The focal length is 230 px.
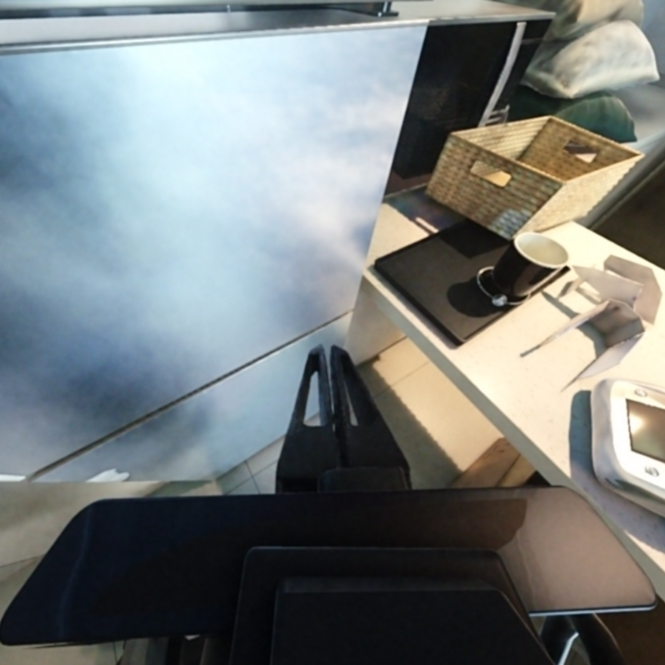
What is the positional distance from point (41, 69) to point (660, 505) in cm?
64.7

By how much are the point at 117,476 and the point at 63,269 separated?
19.44 inches

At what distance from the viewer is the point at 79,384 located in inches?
9.57

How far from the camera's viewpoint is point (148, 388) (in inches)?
12.27

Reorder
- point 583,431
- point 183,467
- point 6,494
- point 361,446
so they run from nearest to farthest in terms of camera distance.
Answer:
1. point 361,446
2. point 583,431
3. point 6,494
4. point 183,467

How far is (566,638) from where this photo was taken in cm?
6.2

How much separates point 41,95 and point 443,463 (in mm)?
1389

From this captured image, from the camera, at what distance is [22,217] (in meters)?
0.145

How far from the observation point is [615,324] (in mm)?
459

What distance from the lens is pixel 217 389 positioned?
16.59 inches

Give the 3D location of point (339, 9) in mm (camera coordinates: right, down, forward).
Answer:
(2, -263, 223)

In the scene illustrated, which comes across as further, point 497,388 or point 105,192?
point 497,388

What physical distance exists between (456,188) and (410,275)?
0.911ft

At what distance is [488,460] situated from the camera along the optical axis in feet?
3.307

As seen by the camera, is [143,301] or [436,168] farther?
[436,168]

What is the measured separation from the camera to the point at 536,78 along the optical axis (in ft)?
2.769

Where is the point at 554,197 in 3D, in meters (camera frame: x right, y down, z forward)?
(0.420, -0.250, 0.507)
